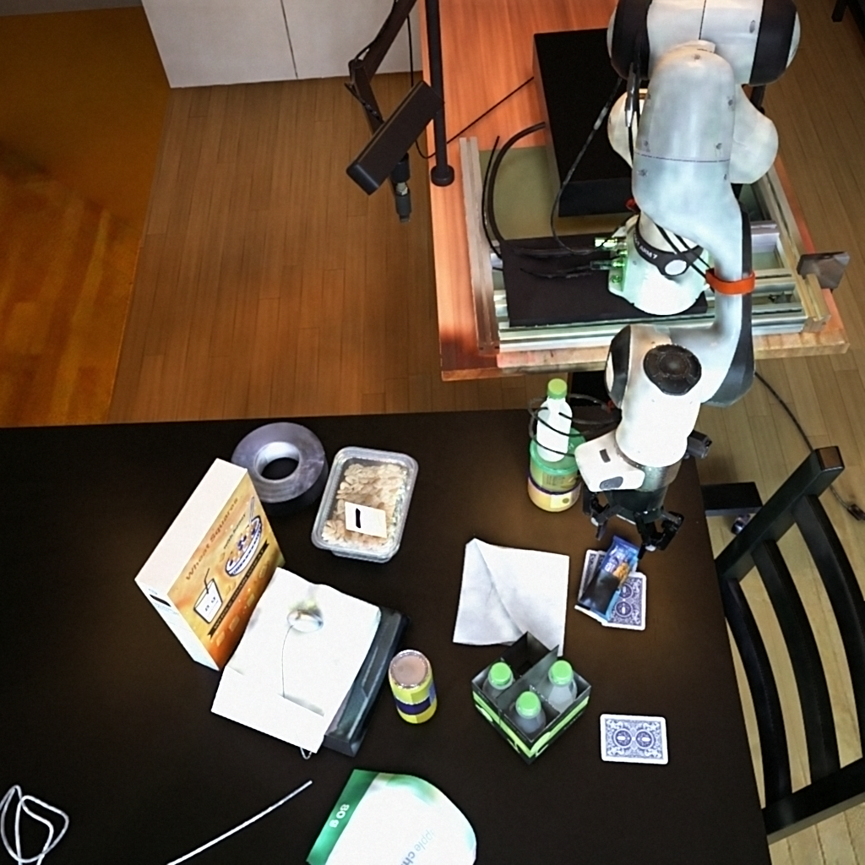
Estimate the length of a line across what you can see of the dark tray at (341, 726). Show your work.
Physical size ≈ 21.3 cm
Opposite edges: (340, 751), (385, 607)
Apparent size = √((385 − 340)² + (751 − 607)²) = 151 px
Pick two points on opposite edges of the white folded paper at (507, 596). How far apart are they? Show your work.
Physical size ≈ 16.0 cm
Opposite edges: (461, 590), (565, 604)
Apparent size = √((565 − 461)² + (604 − 590)²) = 105 px
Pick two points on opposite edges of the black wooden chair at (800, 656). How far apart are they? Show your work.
Physical size ≈ 42.1 cm
Opposite edges: (776, 491), (825, 819)
Apparent size = √((825 − 776)² + (819 − 491)²) = 332 px
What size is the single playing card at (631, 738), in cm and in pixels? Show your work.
Physical size ≈ 8.8 cm
Opposite edges: (601, 737), (665, 740)
Apparent size = √((665 − 601)² + (740 − 737)²) = 64 px
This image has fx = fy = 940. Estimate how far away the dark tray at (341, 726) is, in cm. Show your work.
Distance = focal length × physical size / apparent size = 940 × 21.3 / 151 = 132.6 cm
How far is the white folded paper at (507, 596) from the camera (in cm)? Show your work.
Distance = focal length × physical size / apparent size = 940 × 16.0 / 105 = 143.2 cm
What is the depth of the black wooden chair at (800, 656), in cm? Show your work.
Distance = focal length × physical size / apparent size = 940 × 42.1 / 332 = 119.2 cm
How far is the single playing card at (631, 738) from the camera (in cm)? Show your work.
Distance = focal length × physical size / apparent size = 940 × 8.8 / 64 = 129.2 cm
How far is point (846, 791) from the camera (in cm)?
111.9
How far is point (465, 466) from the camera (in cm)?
157.7
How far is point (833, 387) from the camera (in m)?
2.511
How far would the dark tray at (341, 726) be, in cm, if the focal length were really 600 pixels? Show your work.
Distance = focal length × physical size / apparent size = 600 × 21.3 / 151 = 84.6 cm
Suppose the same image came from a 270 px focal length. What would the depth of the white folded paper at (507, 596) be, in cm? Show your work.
Distance = focal length × physical size / apparent size = 270 × 16.0 / 105 = 41.1 cm
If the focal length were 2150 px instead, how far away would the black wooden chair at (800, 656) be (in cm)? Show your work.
Distance = focal length × physical size / apparent size = 2150 × 42.1 / 332 = 272.6 cm
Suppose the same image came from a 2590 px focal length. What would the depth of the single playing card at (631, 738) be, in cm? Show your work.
Distance = focal length × physical size / apparent size = 2590 × 8.8 / 64 = 356.1 cm
